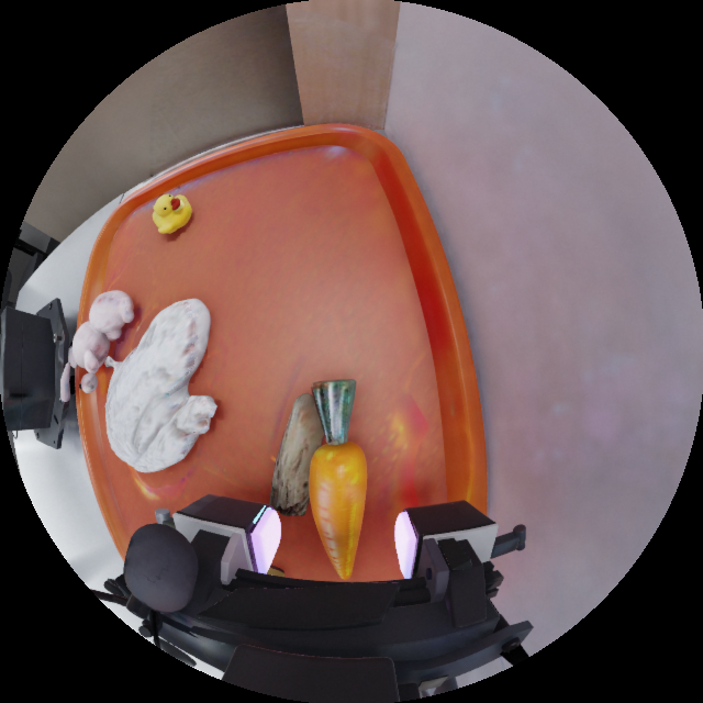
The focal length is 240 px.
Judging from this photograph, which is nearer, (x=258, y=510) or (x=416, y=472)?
(x=258, y=510)

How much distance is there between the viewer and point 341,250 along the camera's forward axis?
0.136 meters

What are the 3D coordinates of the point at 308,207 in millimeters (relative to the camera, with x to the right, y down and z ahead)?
(-29, -96, 140)

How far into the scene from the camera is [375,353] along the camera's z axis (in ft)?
0.421

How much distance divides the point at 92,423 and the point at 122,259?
144mm

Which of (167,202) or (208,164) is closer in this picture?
(167,202)

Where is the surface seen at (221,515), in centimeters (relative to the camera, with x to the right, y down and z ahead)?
(-4.5, 5.6, 6.2)

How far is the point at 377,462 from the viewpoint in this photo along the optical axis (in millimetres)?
121

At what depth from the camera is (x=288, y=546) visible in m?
0.113

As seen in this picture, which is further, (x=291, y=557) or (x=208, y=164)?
(x=208, y=164)

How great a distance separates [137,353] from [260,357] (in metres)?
0.082

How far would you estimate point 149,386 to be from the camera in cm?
10.5

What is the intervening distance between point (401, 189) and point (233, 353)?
0.475 feet

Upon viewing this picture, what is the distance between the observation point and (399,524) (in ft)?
0.245

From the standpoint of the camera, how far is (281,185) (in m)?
0.143

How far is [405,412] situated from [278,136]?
0.224m

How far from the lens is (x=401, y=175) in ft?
0.426
